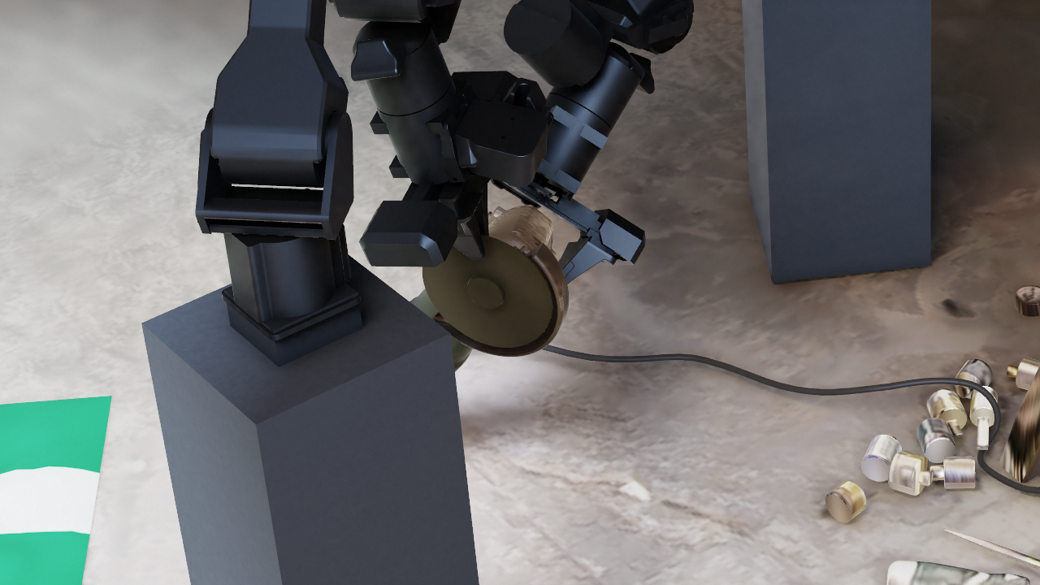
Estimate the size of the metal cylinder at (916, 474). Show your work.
Real span ≈ 3.6 cm
Edges: (889, 466), (932, 480)
Span in the image = √((932 - 889)² + (480 - 466)²) = 45 px
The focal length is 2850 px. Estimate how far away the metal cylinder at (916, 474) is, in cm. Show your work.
Distance = focal length × real span / span in the image = 2850 × 3.6 / 45 = 228.0 cm
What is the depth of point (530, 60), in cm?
215.8
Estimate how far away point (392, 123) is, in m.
1.992
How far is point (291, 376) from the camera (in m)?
1.727
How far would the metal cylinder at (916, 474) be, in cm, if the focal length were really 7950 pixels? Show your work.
Distance = focal length × real span / span in the image = 7950 × 3.6 / 45 = 636.0 cm
